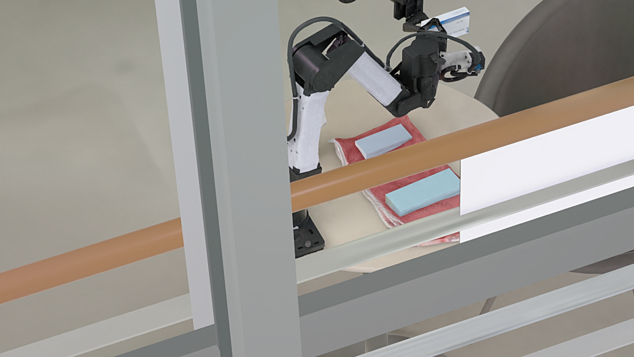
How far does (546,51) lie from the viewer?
4.908 m

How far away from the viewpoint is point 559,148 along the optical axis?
3844mm

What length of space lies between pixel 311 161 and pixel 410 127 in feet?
1.233

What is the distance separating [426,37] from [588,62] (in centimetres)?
86.5

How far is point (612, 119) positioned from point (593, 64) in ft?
3.490

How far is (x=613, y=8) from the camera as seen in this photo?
15.939 feet

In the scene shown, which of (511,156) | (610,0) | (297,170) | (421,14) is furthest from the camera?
(610,0)

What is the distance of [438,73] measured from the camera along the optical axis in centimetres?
420.4

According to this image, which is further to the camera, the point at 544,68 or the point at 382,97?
the point at 544,68

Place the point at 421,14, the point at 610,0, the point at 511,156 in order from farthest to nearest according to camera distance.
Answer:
1. the point at 610,0
2. the point at 421,14
3. the point at 511,156

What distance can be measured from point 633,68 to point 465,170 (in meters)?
1.211

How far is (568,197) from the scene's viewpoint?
394.4cm

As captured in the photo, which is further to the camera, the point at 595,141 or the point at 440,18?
the point at 440,18

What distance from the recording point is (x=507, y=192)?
12.683 ft

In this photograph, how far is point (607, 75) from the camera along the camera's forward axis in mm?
4894

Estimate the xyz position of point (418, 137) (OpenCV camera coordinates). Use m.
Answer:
(0.214, -0.088, 4.357)

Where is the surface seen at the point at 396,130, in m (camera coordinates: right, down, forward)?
(0.168, -0.101, 4.369)

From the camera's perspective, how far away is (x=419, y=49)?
13.514 ft

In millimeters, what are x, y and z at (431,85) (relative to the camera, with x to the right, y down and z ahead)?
(232, -188, 4161)

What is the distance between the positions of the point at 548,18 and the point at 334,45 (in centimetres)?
103.2

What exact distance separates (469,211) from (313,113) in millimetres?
383

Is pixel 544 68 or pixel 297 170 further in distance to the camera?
pixel 544 68

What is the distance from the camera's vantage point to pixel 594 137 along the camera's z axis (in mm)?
3864
